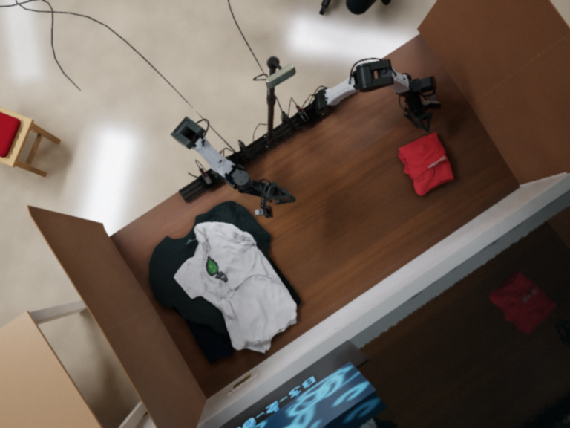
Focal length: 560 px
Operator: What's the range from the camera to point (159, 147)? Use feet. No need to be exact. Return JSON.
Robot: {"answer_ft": 10}
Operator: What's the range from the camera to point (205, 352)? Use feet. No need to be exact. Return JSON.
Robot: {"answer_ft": 8}
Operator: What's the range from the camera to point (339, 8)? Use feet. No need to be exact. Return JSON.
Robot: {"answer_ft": 11}
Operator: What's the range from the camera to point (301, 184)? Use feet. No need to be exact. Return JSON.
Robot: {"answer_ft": 8}
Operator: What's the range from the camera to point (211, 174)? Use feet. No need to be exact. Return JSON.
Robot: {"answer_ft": 8}
